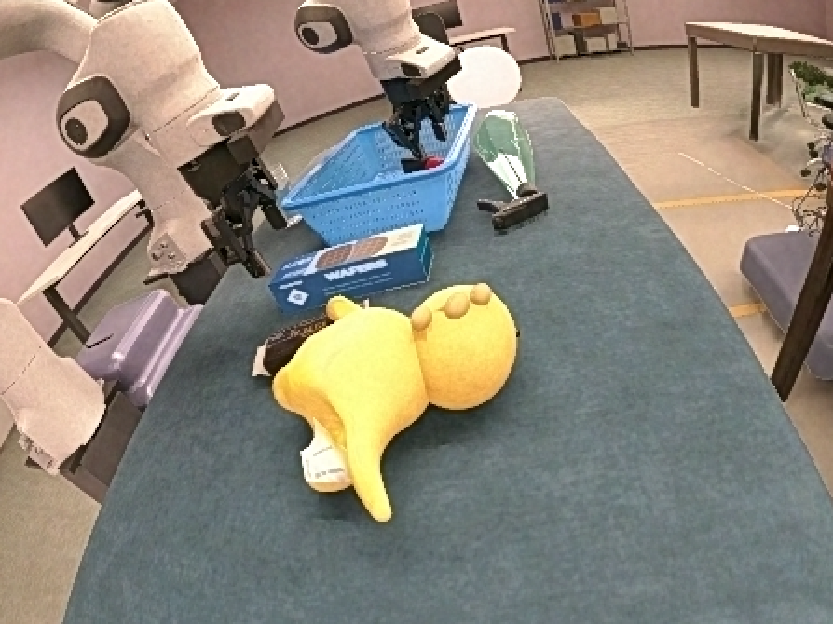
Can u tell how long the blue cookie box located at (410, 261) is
20.8 centimeters
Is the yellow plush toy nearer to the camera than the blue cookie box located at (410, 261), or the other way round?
The yellow plush toy
